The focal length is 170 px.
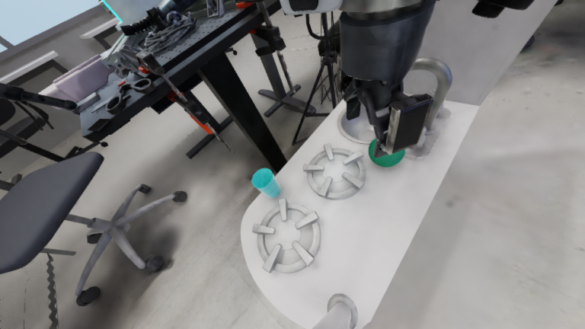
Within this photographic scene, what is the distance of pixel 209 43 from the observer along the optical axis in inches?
14.41

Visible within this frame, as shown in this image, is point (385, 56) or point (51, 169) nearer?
point (385, 56)

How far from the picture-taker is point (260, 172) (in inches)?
14.98

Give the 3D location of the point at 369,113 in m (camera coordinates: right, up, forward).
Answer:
(0.091, 0.060, 0.199)

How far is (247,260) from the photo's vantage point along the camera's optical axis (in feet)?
1.120

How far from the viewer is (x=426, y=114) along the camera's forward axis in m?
0.159

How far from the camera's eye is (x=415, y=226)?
293 mm

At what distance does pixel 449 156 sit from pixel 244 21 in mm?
523

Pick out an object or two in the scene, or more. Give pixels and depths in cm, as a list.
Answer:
- office chair (54, 198): 63.2 cm
- black scissors (121, 100): 29.2 cm
- coiled gray cable (151, 39): 39.7 cm
- teal cup (264, 180): 40.1 cm

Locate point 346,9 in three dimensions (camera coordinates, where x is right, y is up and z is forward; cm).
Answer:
(4.1, 11.8, 12.9)

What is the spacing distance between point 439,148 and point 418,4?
0.326 m

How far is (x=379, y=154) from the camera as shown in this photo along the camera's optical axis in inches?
9.39

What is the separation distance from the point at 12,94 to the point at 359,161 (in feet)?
2.148

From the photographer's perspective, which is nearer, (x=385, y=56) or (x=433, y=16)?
(x=385, y=56)

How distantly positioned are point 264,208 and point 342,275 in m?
0.203

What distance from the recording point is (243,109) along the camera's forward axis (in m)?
0.541

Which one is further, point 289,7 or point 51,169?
point 51,169

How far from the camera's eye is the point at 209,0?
42.2 centimetres
